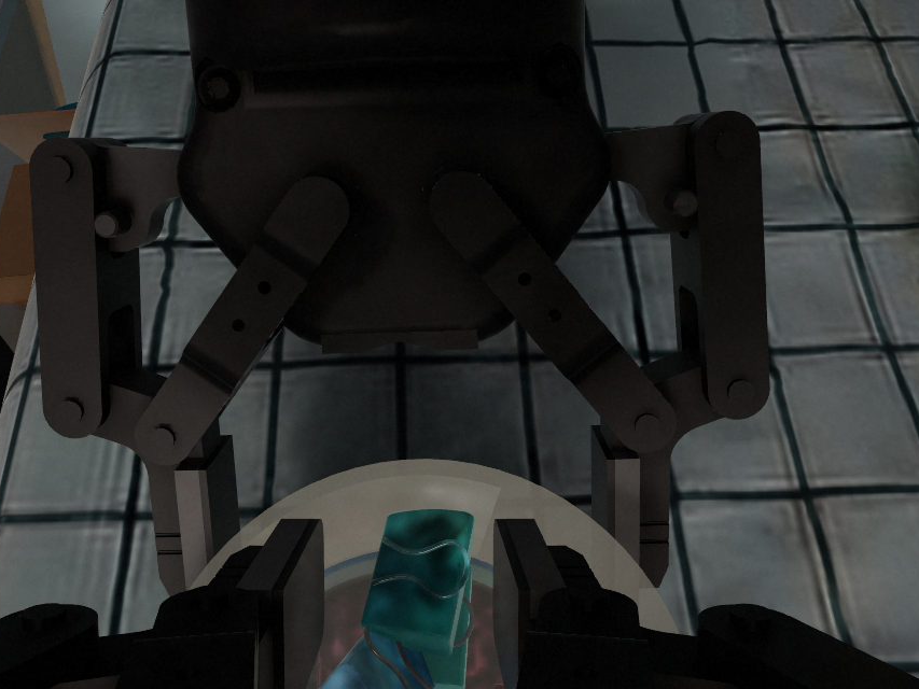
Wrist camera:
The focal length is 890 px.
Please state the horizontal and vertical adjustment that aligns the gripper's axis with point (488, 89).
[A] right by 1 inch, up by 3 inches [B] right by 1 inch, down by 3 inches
A

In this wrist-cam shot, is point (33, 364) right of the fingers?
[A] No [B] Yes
A

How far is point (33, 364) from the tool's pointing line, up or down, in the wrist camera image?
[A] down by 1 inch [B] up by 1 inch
B

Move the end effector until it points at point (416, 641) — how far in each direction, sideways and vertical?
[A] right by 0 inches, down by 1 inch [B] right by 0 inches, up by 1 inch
A

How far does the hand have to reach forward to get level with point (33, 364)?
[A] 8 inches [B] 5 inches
B

